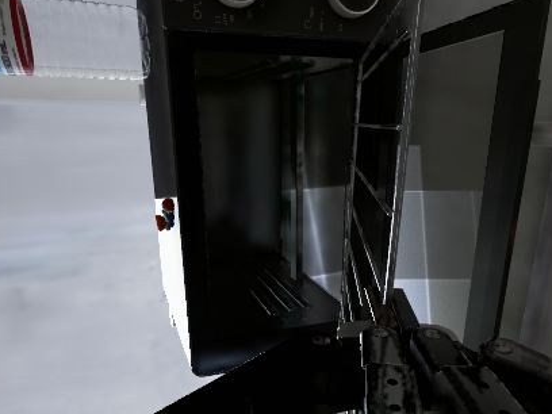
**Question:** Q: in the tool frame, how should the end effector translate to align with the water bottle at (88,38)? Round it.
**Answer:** Left by 9 in and up by 6 in.

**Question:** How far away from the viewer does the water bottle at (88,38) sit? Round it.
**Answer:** Roughly 14 in.

